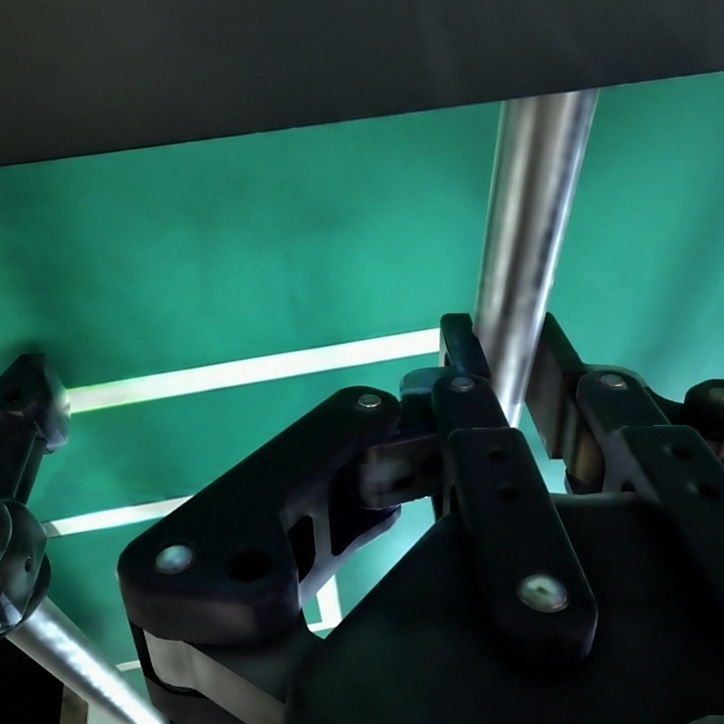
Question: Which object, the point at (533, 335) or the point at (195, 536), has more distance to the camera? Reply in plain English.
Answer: Between the point at (533, 335) and the point at (195, 536), the greater distance from the camera belongs to the point at (533, 335).

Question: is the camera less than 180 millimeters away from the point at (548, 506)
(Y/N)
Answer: Y

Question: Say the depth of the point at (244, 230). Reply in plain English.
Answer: In camera coordinates, the point at (244, 230) has a depth of 207 millimeters.

